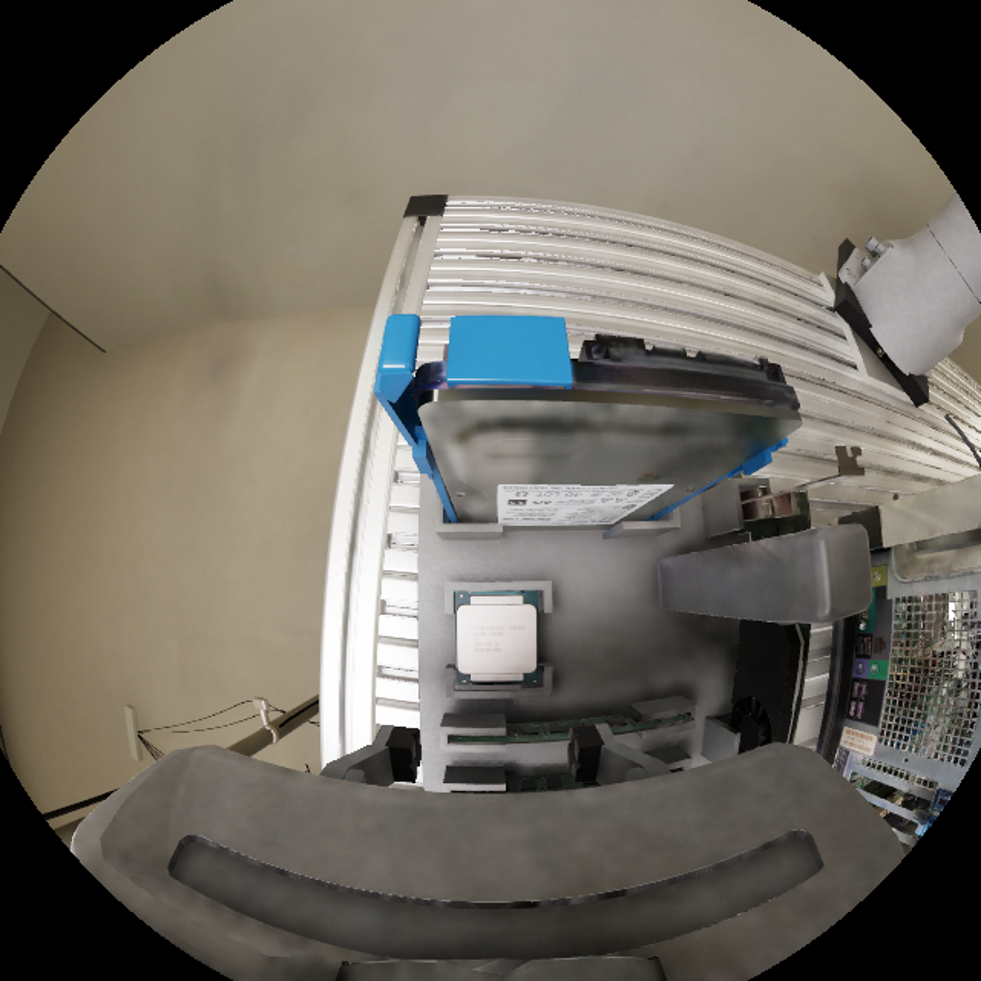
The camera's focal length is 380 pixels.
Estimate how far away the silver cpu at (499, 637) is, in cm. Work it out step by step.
Actual size ≈ 4.4 cm
Edges: (455, 637), (538, 637)
Size in the image = 538 - 455 = 83 px
Depth = focal length × actual size / size in the image = 380 × 4.4 / 83 = 20.1 cm
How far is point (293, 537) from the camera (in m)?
1.082
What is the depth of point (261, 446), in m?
1.155
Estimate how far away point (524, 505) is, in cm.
14.8
